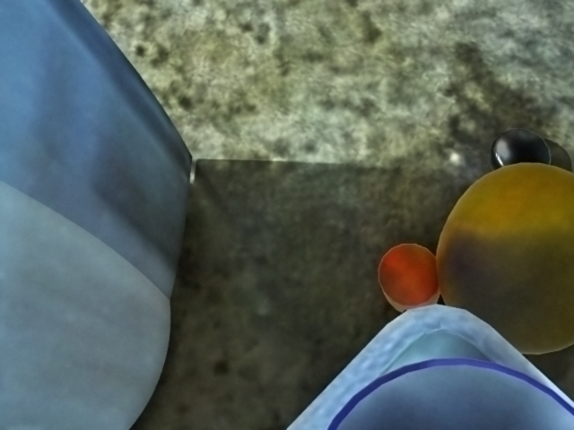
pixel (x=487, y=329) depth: 246 mm
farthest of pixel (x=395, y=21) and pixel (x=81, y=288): Pixel (x=395, y=21)
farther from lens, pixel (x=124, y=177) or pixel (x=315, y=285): Pixel (x=315, y=285)
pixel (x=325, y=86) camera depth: 412 mm
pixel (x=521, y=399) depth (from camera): 201 mm
